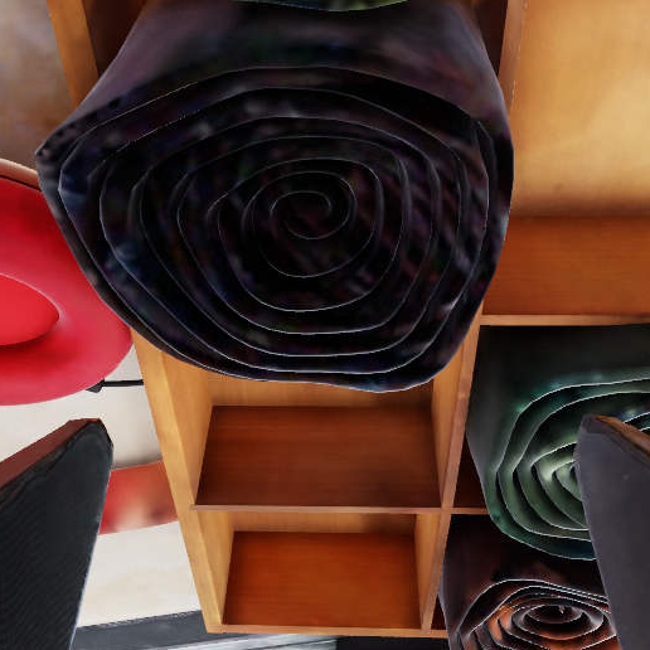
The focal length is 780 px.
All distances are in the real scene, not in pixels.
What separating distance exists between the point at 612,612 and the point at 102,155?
0.390 feet

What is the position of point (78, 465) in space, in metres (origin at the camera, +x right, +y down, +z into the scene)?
(-0.043, 0.024, 0.134)

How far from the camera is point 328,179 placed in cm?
15.6

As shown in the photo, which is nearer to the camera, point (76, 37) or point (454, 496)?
point (76, 37)

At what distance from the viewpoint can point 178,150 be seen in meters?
0.142

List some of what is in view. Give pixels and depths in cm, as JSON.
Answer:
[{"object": "dark rolled cloth", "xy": [306, 122], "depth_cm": 14.0}]

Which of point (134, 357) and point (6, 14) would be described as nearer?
point (6, 14)

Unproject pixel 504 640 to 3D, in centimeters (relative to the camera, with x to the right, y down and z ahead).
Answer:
(6.5, 11.4, 28.1)

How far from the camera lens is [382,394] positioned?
0.284 m

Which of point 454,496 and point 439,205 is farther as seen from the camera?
point 454,496

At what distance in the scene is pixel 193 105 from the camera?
138mm

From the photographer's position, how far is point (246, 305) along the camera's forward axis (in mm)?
167

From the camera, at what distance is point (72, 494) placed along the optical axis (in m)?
0.131

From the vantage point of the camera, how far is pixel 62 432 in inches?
5.28

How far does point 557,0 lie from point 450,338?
8.8 centimetres

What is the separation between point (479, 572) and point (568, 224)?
0.375 feet

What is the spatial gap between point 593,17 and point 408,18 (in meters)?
0.075

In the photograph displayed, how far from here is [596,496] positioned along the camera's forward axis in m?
0.138
